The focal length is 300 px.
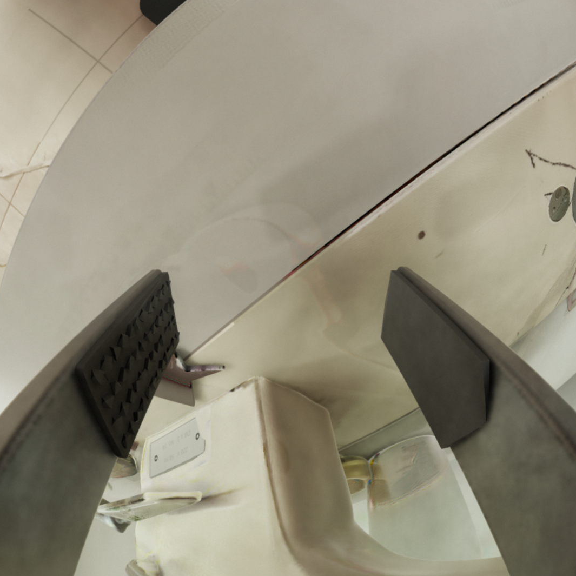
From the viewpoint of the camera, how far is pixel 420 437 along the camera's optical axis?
0.263 metres

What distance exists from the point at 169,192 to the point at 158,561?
200 mm

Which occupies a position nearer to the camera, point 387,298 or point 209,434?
point 387,298

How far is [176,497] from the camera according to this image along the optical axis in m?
0.116

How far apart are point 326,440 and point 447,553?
0.174m

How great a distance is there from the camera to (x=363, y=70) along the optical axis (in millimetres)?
89

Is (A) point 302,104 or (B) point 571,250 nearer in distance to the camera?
(A) point 302,104

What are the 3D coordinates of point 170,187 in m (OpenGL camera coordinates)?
(-0.046, 0.040, -0.107)

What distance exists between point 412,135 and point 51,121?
101.9 cm

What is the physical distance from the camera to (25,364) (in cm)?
14.7

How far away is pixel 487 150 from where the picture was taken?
10.9cm

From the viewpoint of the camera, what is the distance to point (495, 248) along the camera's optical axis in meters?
0.141

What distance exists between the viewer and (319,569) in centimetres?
7.8

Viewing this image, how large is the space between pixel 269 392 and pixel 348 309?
6.7 centimetres

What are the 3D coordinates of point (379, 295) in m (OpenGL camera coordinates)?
(0.047, -0.003, -0.149)

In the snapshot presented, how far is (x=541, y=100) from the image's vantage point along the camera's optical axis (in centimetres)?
9.2

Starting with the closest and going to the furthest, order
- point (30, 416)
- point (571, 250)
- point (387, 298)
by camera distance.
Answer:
point (30, 416), point (387, 298), point (571, 250)

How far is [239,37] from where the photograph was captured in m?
0.078

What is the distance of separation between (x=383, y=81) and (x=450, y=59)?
3.6cm

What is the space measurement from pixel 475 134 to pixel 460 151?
0.042 ft

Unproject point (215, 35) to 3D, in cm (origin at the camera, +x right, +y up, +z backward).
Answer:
(-2.4, 8.9, -7.6)

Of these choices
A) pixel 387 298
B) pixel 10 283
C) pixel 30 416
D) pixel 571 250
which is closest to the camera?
pixel 30 416

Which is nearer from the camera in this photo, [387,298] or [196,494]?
[387,298]
